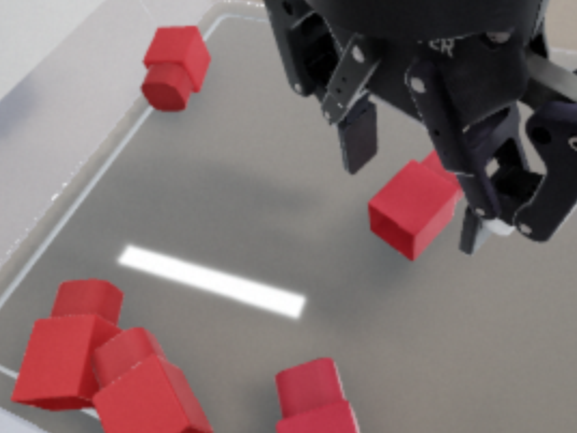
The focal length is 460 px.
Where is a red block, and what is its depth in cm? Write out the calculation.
Pixel: (416, 225)
Edge pixels: (391, 178), (441, 228)
Span in the image = sqrt((441 - 391)^2 + (228 - 178)^2) = 71 px
Physical span: about 3.9 cm
Distance = focal length * physical span / span in the image = 460 * 3.9 / 71 = 25.3 cm
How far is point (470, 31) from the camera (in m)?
0.113
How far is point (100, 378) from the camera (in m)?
0.213
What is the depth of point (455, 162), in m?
0.159
